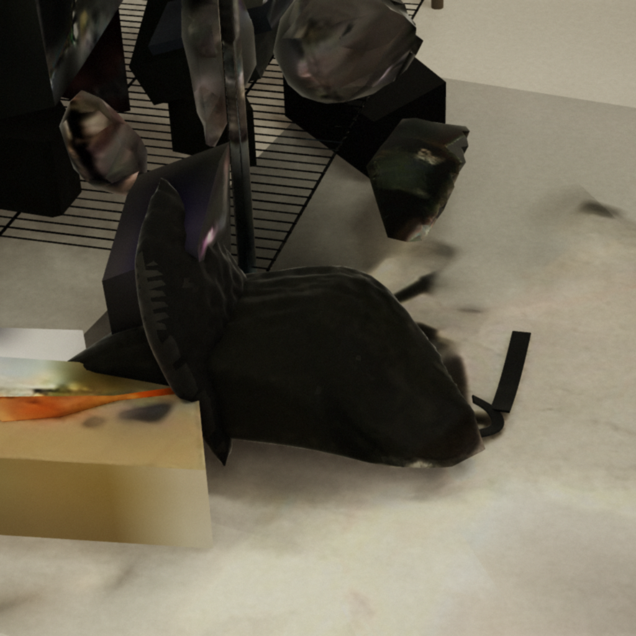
The rucksack at column 270, row 369 — depth?
Answer:
1.80m.
How far away from the viewer does the spot at column 358, row 136 sit?
Answer:
2.49m.
How far off is the spot at column 371, row 317 from whoever took this picture?
Answer:
1.89m.
Distance, the spot at column 325, row 311 to the rucksack at column 270, row 369?
Answer:
0.11m.
How far apart are the spot at column 179, row 217 and the spot at column 218, row 298 in real space, point to point?
Answer:
0.11m.
